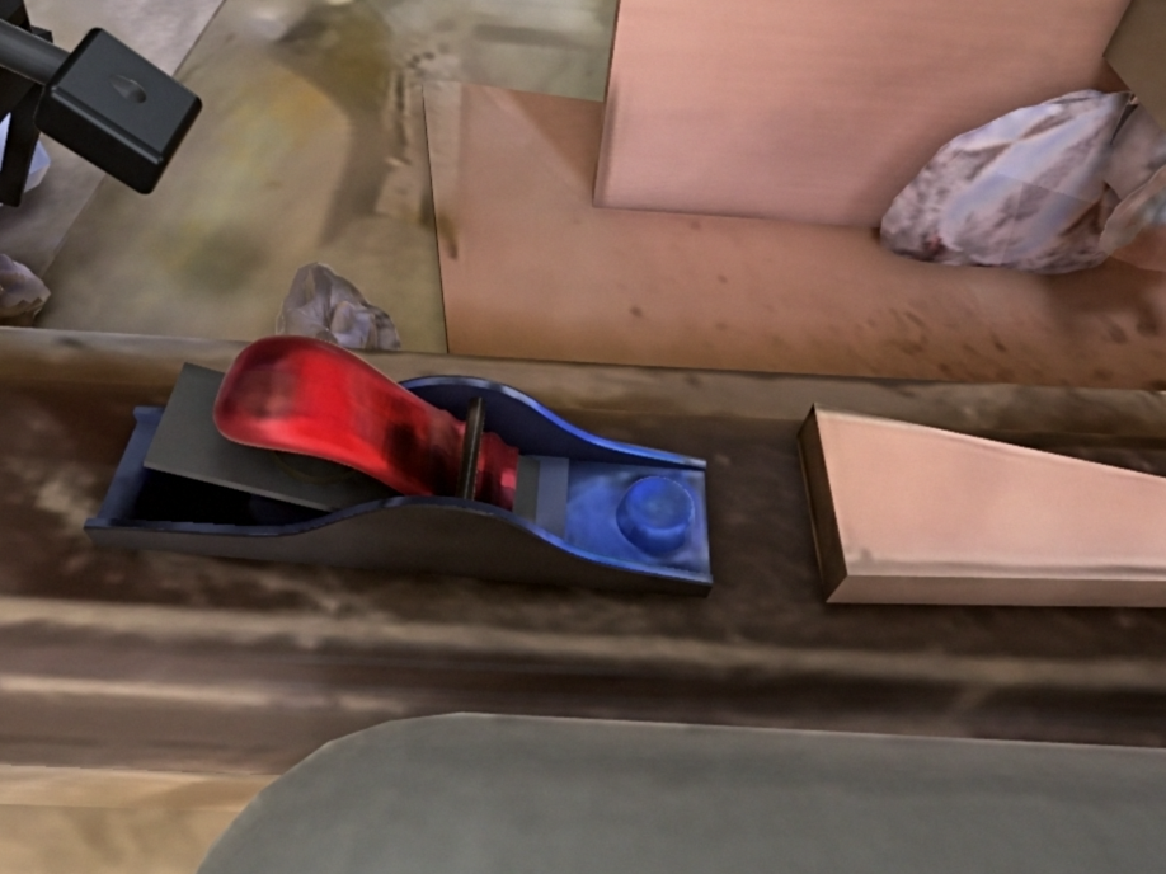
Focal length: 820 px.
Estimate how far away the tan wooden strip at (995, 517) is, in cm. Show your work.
Actual size ≈ 5.0 cm
Endpoints: (994, 604), (996, 442)
Apparent size = √((996 - 994)² + (604 - 442)²) = 162 px
Depth = focal length · actual size / apparent size = 820 · 5.0 / 162 = 25.3 cm
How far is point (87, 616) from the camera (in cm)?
22.0
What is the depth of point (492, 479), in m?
0.226
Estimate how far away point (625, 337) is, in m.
0.381
